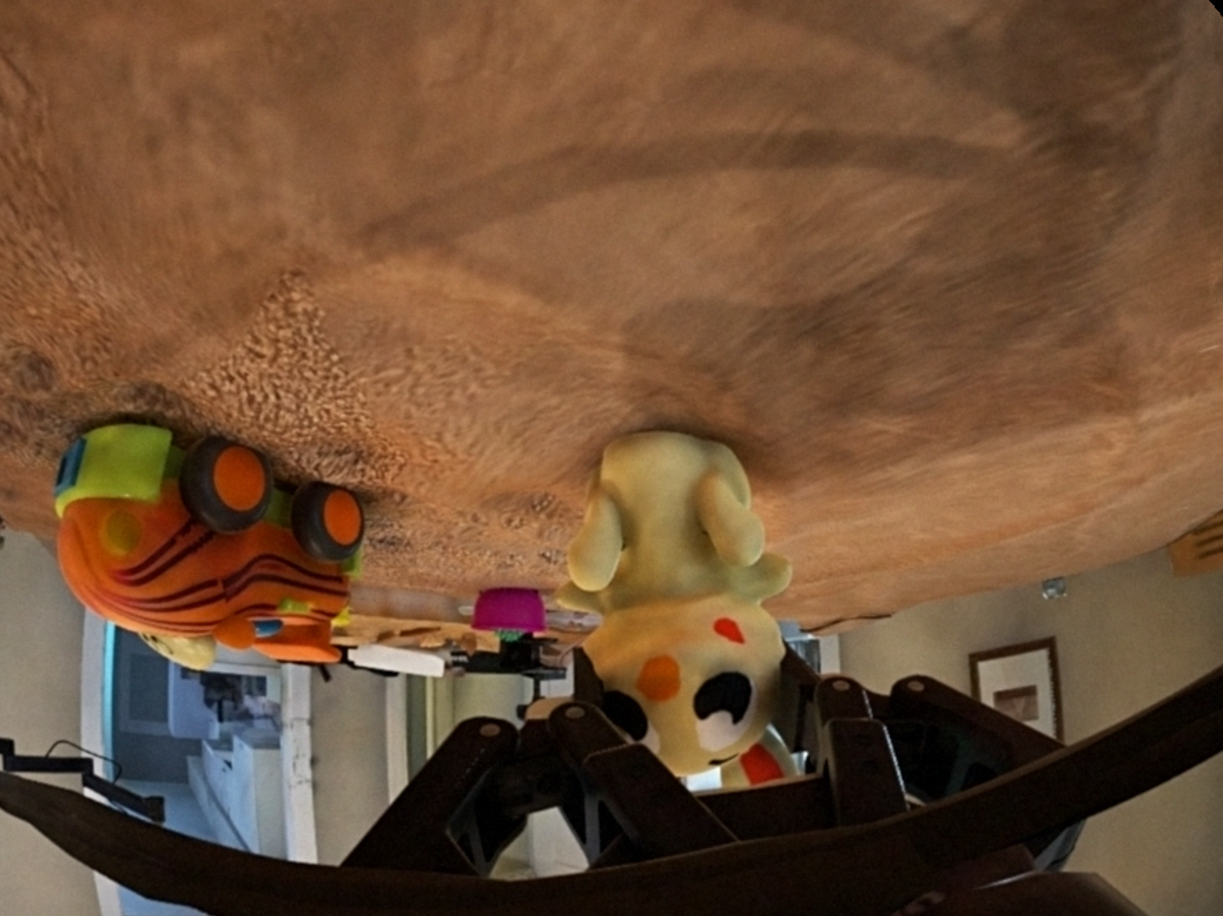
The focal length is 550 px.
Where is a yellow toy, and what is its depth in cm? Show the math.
Pixel: (676, 527)
Opposite edges: (667, 431), (680, 776)
Size in pixels = √((680 - 667)² + (776 - 431)²) = 345 px
Actual size ≈ 9.4 cm
Distance = focal length · actual size / size in pixels = 550 · 9.4 / 345 = 15.0 cm
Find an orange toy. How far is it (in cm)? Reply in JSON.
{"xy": [195, 560], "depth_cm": 12.3}
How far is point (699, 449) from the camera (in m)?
0.159
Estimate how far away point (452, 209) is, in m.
0.067
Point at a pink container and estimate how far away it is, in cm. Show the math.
Pixel: (509, 614)
Opposite edges: (474, 609), (545, 609)
Size in pixels = 545 - 474 = 71 px
Actual size ≈ 5.4 cm
Distance = focal length · actual size / size in pixels = 550 · 5.4 / 71 = 41.8 cm
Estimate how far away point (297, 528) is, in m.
0.159
